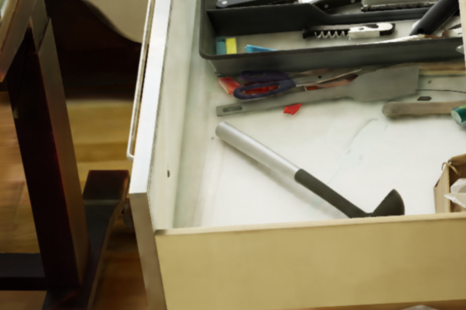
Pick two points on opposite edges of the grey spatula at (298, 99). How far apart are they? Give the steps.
True span ≈ 26.3 cm
Edge pixels: (216, 115), (418, 78)
Apparent span = √((418 - 216)² + (115 - 78)²) = 205 px
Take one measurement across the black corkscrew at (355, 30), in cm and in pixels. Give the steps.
True span ≈ 12.4 cm
Edge pixels: (302, 33), (395, 29)
Apparent span = √((395 - 302)² + (33 - 29)²) = 93 px
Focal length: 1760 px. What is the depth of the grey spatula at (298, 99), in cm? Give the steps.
Depth = focal length · true span / apparent span = 1760 · 26.3 / 205 = 225.8 cm
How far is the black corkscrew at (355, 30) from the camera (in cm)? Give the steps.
Depth = focal length · true span / apparent span = 1760 · 12.4 / 93 = 234.7 cm
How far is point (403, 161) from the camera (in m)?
2.151
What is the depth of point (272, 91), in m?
2.262
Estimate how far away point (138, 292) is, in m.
3.051
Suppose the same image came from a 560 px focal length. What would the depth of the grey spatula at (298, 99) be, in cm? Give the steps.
Depth = focal length · true span / apparent span = 560 · 26.3 / 205 = 71.8 cm
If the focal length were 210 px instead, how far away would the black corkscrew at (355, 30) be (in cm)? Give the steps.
Depth = focal length · true span / apparent span = 210 · 12.4 / 93 = 28.0 cm
